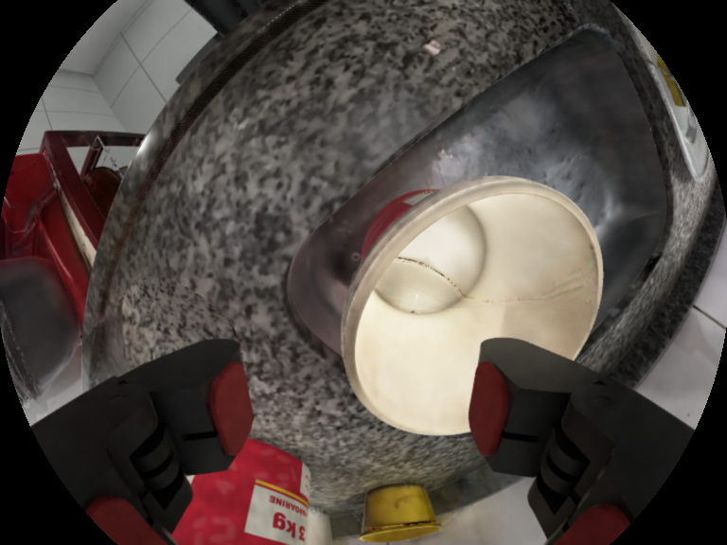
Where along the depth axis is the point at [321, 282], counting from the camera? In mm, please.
around 268 mm
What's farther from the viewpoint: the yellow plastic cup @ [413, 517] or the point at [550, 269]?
the yellow plastic cup @ [413, 517]
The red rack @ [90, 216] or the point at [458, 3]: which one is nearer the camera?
the point at [458, 3]
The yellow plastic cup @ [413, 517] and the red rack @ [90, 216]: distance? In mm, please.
around 664 mm
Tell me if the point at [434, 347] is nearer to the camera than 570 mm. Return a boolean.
true
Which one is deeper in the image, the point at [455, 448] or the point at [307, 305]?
the point at [455, 448]
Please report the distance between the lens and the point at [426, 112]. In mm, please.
around 124 mm
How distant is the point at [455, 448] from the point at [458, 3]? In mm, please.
around 432 mm
